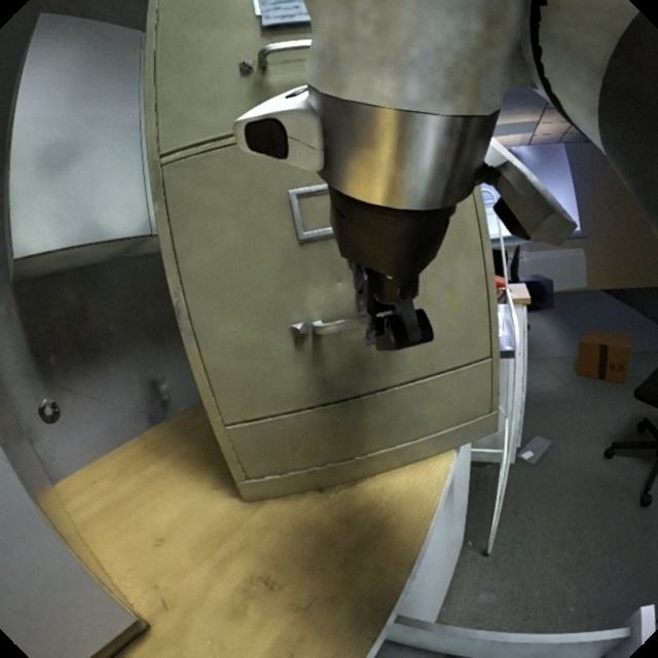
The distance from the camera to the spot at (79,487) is 39 centimetres.
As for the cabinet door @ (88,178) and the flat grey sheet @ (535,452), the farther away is the flat grey sheet.
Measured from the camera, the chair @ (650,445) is 86 centimetres away.
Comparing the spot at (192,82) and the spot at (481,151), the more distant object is the spot at (192,82).
